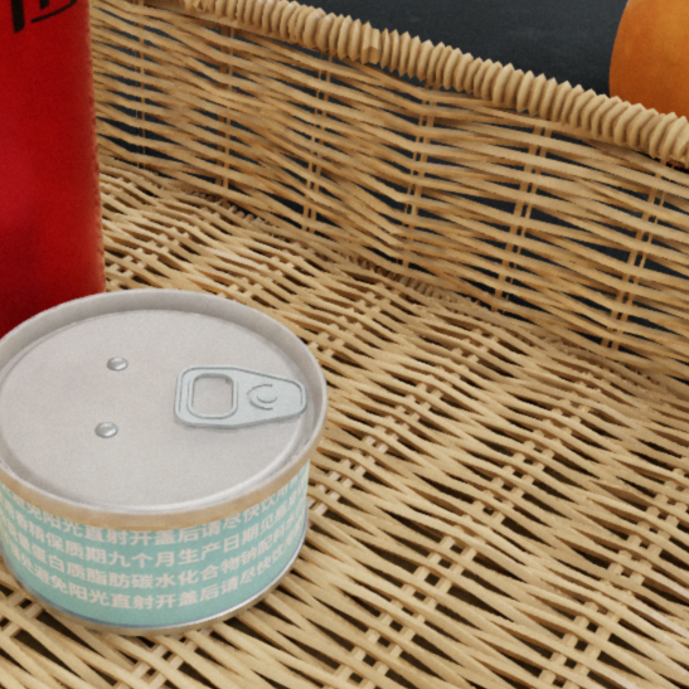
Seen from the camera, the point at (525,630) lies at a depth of 0.20 m.
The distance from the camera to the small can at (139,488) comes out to 0.17 m.
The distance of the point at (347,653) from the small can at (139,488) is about 0.05 m.
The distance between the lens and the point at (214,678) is 0.18 m.
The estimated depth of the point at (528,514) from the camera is 0.23 m.
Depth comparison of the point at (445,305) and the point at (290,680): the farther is the point at (445,305).
